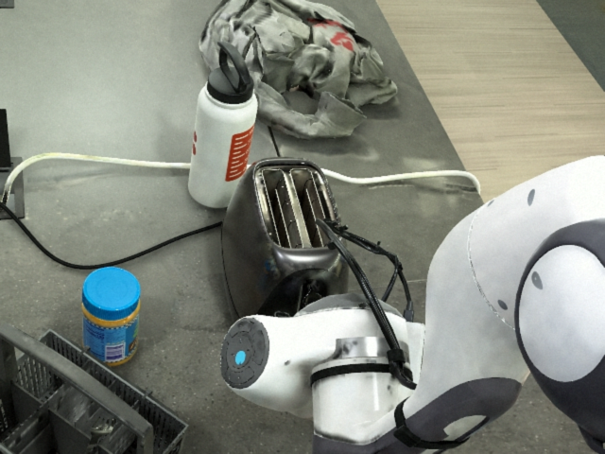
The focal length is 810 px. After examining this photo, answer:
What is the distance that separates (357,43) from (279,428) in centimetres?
87.7

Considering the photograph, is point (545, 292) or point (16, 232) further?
point (16, 232)

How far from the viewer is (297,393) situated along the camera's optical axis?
0.795 meters

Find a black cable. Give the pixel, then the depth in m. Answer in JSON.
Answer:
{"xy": [50, 255], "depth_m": 1.212}

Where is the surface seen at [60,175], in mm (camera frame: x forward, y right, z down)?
(1332, -396, -84)

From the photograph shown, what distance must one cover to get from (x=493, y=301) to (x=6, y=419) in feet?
2.308

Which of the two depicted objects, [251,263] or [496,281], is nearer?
[496,281]

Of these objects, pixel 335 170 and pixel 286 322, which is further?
pixel 335 170

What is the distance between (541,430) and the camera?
1.170 meters

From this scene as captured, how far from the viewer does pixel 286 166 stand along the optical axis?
3.885 ft

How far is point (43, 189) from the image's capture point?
1.304m

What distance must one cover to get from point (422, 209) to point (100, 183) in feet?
1.824

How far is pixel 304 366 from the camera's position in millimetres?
772

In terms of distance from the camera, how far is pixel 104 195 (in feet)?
4.330

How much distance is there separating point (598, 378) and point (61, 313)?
91.3cm

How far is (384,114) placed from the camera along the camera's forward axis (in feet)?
5.261

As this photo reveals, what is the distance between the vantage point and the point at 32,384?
1.026m

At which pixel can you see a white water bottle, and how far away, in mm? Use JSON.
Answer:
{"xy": [215, 175], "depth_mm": 1284}

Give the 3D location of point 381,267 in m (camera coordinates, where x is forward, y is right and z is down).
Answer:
(1.332, 0.129, 0.066)
